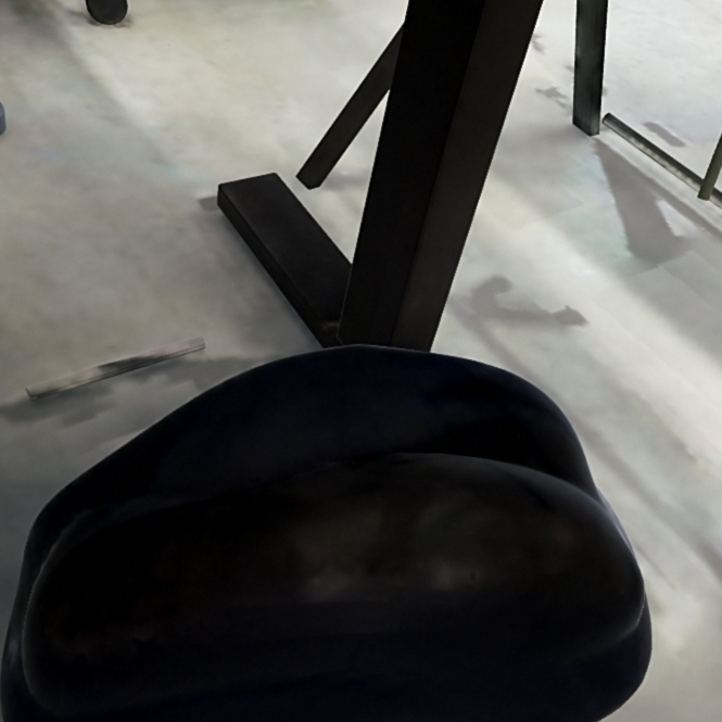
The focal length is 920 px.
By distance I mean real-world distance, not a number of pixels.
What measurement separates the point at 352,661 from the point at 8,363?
0.530 m

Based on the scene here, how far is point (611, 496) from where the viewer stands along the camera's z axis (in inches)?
32.48

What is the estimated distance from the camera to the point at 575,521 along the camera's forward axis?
39.1 centimetres

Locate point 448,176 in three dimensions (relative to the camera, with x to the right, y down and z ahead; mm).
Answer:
(62, -131, 651)

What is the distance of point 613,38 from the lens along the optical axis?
1.506 meters

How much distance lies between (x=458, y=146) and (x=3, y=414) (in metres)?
0.440

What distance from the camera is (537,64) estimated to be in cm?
139.4

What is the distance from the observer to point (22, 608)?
0.445 metres

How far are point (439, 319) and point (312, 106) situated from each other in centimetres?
53.4

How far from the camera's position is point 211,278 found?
0.936 m

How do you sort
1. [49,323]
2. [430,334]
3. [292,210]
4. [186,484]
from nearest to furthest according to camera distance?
[186,484], [430,334], [49,323], [292,210]

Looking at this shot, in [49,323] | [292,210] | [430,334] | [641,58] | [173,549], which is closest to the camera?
[173,549]

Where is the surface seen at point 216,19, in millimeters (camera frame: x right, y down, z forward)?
(-207, -491, 1320)

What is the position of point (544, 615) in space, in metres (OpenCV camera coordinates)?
(0.080, 0.111, 0.401)

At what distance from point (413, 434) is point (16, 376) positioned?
0.496 meters

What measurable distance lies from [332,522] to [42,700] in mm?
155

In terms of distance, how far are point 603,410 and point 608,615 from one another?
0.511 meters

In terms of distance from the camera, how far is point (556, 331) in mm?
970

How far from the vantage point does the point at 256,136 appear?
1.130m

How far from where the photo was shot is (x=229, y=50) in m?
1.264

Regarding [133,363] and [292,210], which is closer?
[133,363]

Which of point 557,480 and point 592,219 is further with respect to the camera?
point 592,219

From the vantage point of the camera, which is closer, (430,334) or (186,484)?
(186,484)
